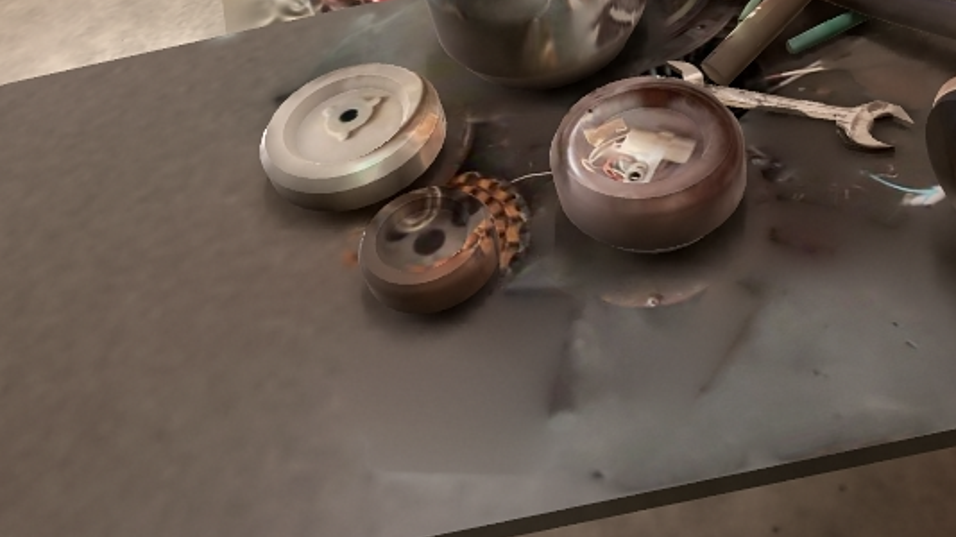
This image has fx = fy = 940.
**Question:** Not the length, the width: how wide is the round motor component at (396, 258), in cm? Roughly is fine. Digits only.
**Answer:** 11

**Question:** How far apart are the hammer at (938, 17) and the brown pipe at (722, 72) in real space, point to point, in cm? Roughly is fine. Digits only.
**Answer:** 20

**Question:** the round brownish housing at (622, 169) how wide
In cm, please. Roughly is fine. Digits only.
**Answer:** 15

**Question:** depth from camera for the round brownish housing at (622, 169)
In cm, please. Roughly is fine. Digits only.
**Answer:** 76

